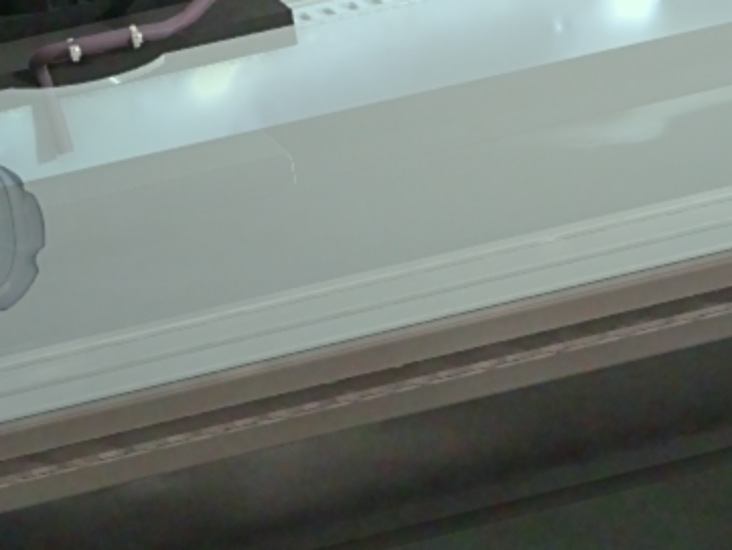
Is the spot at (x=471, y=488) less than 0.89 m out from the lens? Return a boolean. False
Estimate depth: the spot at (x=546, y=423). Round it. ~2.1 m
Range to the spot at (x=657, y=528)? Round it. ~4.0 m
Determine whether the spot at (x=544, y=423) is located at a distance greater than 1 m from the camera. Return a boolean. True
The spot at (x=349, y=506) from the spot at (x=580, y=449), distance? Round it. ~0.1 m
